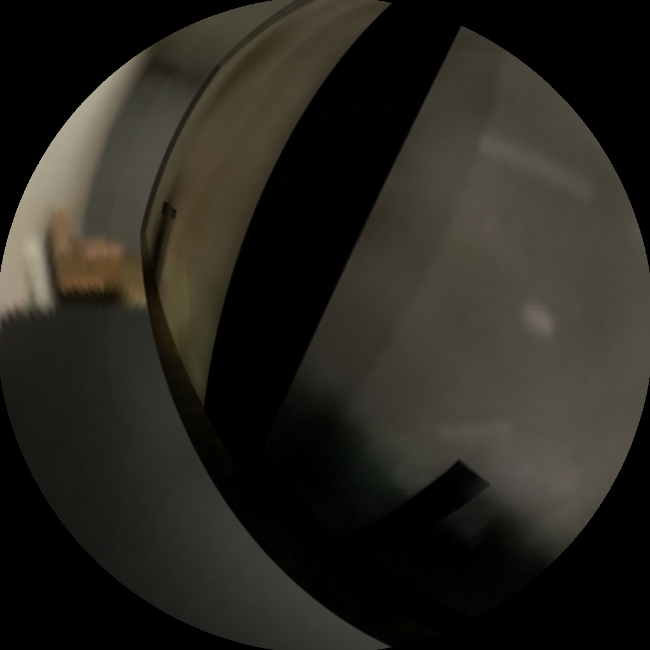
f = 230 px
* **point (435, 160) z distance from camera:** 0.239 meters
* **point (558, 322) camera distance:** 0.161 meters
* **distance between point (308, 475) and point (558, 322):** 0.507 meters
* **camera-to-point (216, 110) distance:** 0.904 meters
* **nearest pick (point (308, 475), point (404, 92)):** Point (404, 92)
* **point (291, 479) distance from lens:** 0.444 meters
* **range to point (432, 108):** 0.222 meters
